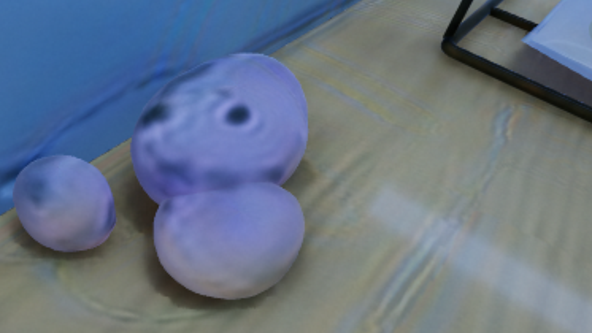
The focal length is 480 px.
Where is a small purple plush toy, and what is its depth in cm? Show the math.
Location: (200, 124)
Edges: (136, 176), (292, 176)
Span in pixels = 292 − 136 = 156 px
Real span ≈ 4.4 cm
Depth = focal length × real span ÷ span in pixels = 480 × 4.4 ÷ 156 = 13.5 cm
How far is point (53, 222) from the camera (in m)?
0.12
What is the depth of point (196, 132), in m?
0.13
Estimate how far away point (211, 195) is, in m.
0.12
